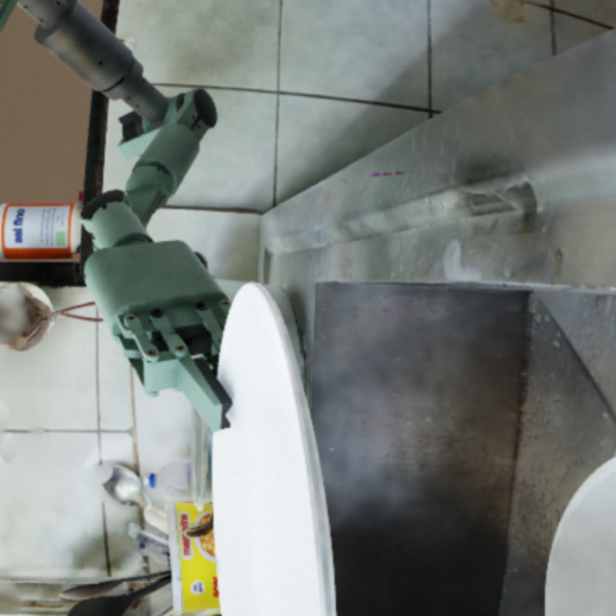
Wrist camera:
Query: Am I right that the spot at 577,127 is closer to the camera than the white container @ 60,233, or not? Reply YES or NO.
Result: YES.
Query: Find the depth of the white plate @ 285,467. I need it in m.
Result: The depth is 0.272 m.
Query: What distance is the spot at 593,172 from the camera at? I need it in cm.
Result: Roughly 23.6 cm.
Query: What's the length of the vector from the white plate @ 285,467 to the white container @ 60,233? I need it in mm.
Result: Estimated: 841 mm.
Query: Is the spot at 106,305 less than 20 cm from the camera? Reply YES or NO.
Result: NO.
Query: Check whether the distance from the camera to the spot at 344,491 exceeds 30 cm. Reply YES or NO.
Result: YES.
